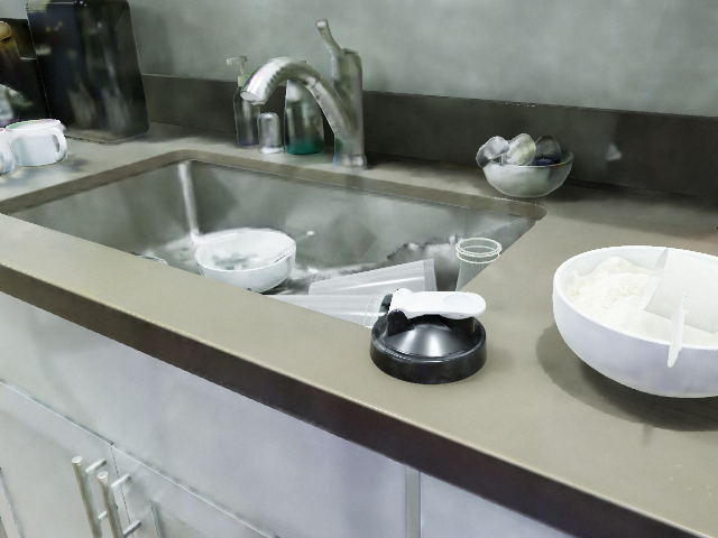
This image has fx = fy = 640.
**Not the pixel distance, the real one: how far is the white bowl @ (691, 377) from the bottle lid @ (457, 341) in meters? Tell me briefly.**
Around 0.163 m, point to point.

**How far is it from the small bowl @ (500, 175) over to the white scoop @ (672, 277) in meters? Answer in a sentence.**
I get 0.462 m.

**Please report the distance between the lens and the white mug @ (28, 140). (Unit: meters) Tell me briefly.**
Estimated at 1.093 m.

**Assess if the bottle lid @ (457, 341) is at a larger distance from the camera than the small bowl @ (500, 175). Write 1 for yes and 0 for no.**
0

**For this image, determine the depth of the white scoop @ (672, 277). (Unit: meters) Tell me briefly.**
Around 0.418 m.

**Range to the white bowl @ (691, 377) in meters? Answer in a sentence.**
That's 0.408 m.

